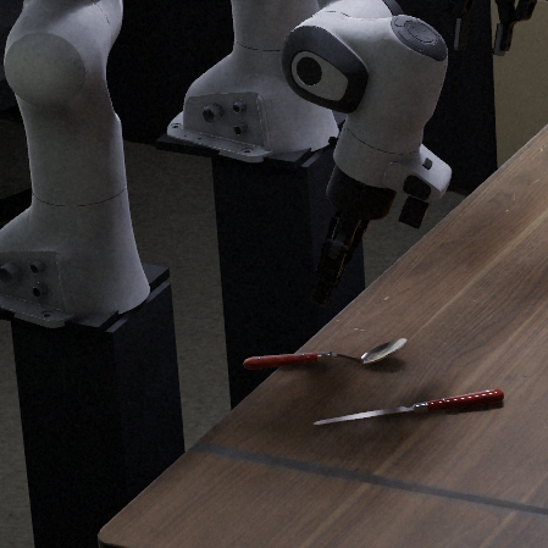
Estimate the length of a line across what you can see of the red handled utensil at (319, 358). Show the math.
Physical span ≈ 17.6 cm
Opposite edges: (245, 368), (399, 349)
Apparent span = sqrt((399 - 245)^2 + (368 - 349)^2) = 155 px
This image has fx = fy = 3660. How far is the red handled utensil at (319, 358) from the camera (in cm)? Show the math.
Distance from the camera = focal length * physical span / apparent span = 3660 * 17.6 / 155 = 415.6 cm
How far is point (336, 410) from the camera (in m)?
4.07
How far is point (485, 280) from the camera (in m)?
4.35
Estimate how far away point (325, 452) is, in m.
3.98
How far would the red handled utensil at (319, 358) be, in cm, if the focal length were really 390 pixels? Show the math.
Distance from the camera = focal length * physical span / apparent span = 390 * 17.6 / 155 = 44.3 cm
